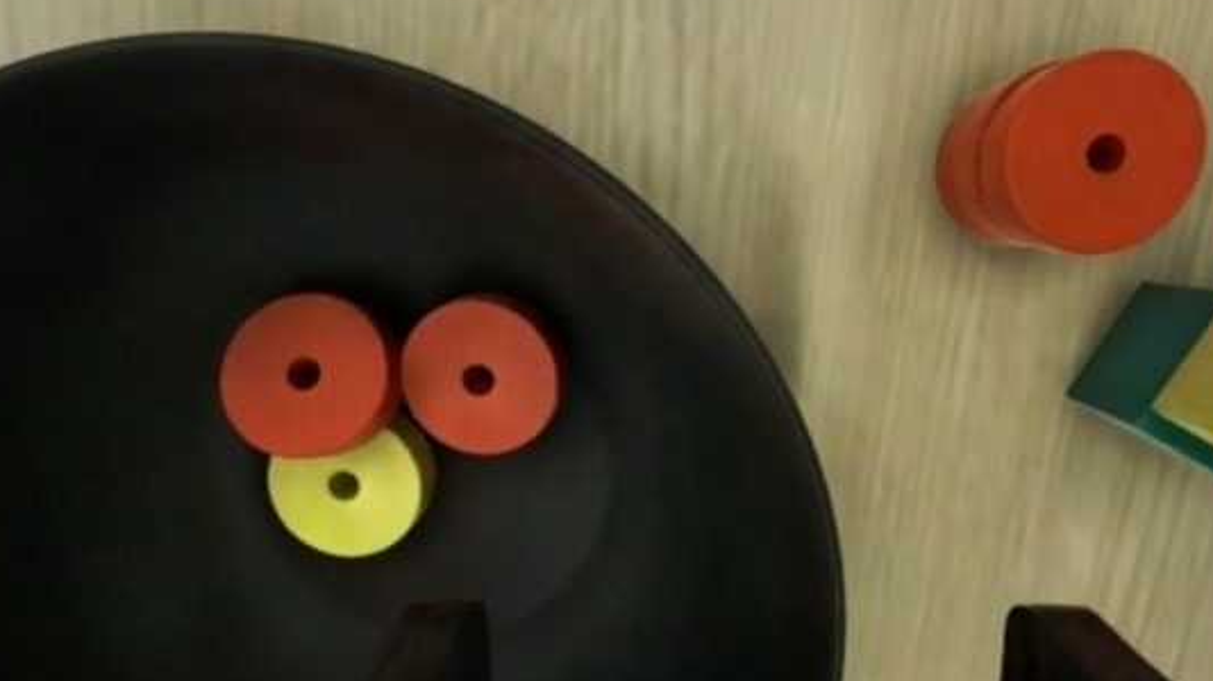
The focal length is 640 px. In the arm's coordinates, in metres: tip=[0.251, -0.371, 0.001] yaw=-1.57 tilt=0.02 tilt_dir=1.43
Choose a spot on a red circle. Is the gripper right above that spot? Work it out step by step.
Red circle: at (357, 400)
Where the gripper would land: (706, 444)
Gap right in the picture ≈ -0.074 m
Gap up in the picture ≈ 0.010 m
Picture right, in the arm's axes = (cos(yaw), sin(yaw)) = (cos(-1.57), sin(-1.57)) = (0.001, -1.000)
Picture up, in the arm's axes = (-sin(yaw), cos(yaw)) = (1.000, 0.001)
Move = gap right * picture right + gap up * picture up = -0.074 * (0.001, -1.000) + 0.010 * (1.000, 0.001) = (0.010, 0.074) m
Target = tip + move = (0.251, -0.371) + (0.010, 0.074) = (0.261, -0.297) m
Distance to move = sqrt(0.010^2 + 0.074^2) = 0.075 m
Lined up (within 0.02 m)? 0.075 >= 0.02, so no
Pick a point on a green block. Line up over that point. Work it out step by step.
Green block: at (1116, 377)
Where the gripper would land: (706, 444)
Gap right in the picture ≈ 0.091 m
Gap up in the picture ≈ 0.012 m
Picture right, in the arm's axes = (cos(yaw), sin(yaw)) = (cos(-1.57), sin(-1.57)) = (0.001, -1.000)
Picture up, in the arm's axes = (-sin(yaw), cos(yaw)) = (1.000, 0.001)
Move = gap right * picture right + gap up * picture up = 0.091 * (0.001, -1.000) + 0.012 * (1.000, 0.001) = (0.012, -0.091) m
Target = tip + move = (0.251, -0.371) + (0.012, -0.091) = (0.263, -0.462) m
Distance to move = sqrt(0.012^2 + (-0.091)^2) = 0.092 m
Lined up before moving (within 0.02 m)? 0.092 >= 0.02, so no
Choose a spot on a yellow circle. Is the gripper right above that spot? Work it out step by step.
Yellow circle: at (405, 452)
Where the gripper would land: (706, 444)
Gap right in the picture ≈ -0.069 m
Gap up in the picture ≈ -0.005 m
Picture right, in the arm's axes = (cos(yaw), sin(yaw)) = (cos(-1.57), sin(-1.57)) = (0.001, -1.000)
Picture up, in the arm's axes = (-sin(yaw), cos(yaw)) = (1.000, 0.001)
Move = gap right * picture right + gap up * picture up = -0.069 * (0.001, -1.000) + (-0.005) * (1.000, 0.001) = (-0.005, 0.069) m
Target = tip + move = (0.251, -0.371) + (-0.005, 0.069) = (0.246, -0.302) m
Distance to move = sqrt((-0.005)^2 + 0.069^2) = 0.069 m
Lined up (within 0.02 m)? 0.069 >= 0.02, so no
